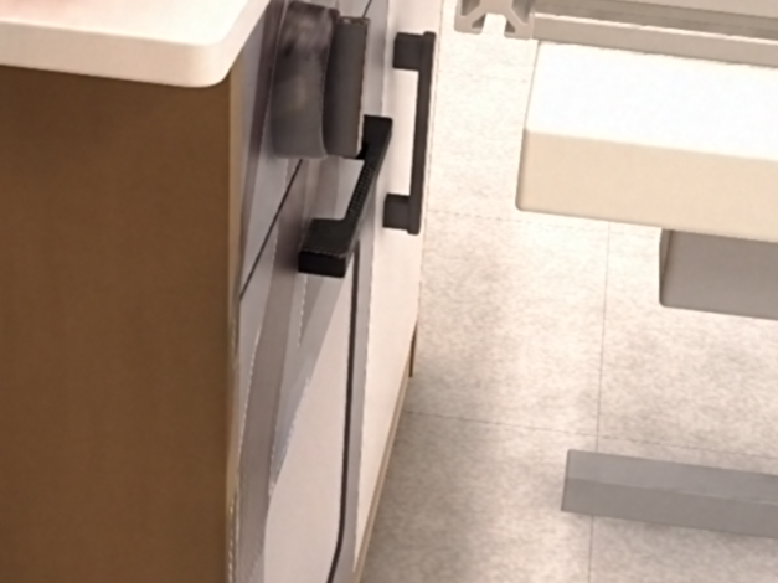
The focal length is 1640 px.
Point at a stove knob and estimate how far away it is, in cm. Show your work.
Pixel: (339, 62)
Endpoints: (312, 159), (325, 6)
Apparent size = √((325 − 312)² + (159 − 6)²) = 154 px
Physical size ≈ 4.7 cm
Depth = focal length × physical size ÷ apparent size = 1640 × 4.7 ÷ 154 = 50.1 cm
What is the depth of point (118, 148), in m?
0.439
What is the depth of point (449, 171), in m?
1.497
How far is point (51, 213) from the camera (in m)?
0.451
